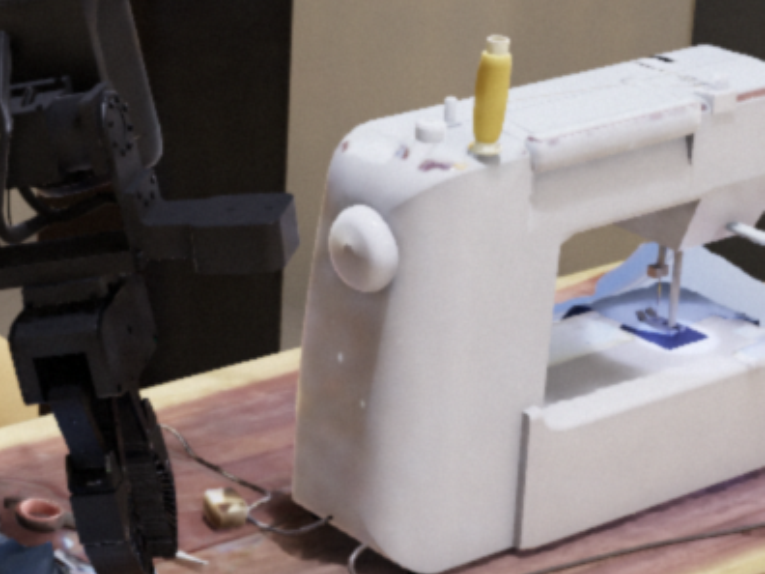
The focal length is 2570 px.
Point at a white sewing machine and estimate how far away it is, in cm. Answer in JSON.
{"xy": [464, 256], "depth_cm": 146.3}
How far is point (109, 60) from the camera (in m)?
1.383
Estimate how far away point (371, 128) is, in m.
1.492
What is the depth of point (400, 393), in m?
1.494
